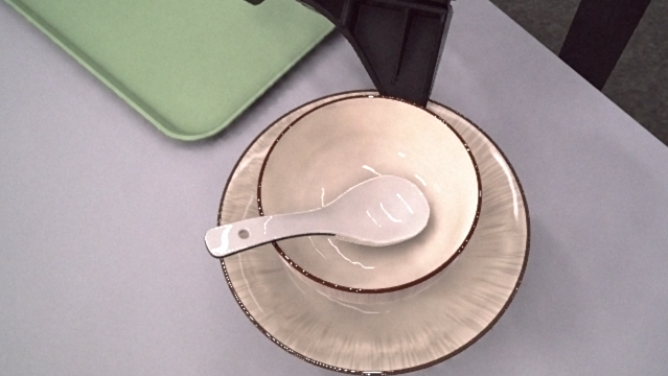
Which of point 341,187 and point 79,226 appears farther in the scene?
point 79,226

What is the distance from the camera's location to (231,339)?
39.1 cm

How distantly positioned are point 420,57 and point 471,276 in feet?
0.453

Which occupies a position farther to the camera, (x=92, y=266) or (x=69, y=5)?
(x=69, y=5)

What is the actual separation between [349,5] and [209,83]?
170 mm

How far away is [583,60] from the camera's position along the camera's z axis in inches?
27.77

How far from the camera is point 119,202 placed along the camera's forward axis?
17.49 inches

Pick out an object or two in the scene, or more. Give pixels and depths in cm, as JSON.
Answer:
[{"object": "white spoon", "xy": [393, 211], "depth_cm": 34.8}]

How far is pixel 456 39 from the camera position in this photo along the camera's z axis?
0.489 meters

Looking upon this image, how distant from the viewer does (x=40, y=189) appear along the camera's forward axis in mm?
454

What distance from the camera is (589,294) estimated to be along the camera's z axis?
385 millimetres

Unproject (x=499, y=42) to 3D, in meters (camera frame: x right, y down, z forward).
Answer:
(0.139, -0.122, 0.484)

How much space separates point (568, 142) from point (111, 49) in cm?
38.7

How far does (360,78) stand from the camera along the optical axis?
1.568ft

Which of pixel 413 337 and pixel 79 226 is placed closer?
pixel 413 337

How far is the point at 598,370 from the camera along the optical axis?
364mm

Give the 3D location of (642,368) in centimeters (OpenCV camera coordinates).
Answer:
(19.2, 11.2, 36.3)

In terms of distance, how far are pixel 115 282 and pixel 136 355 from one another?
0.055 meters
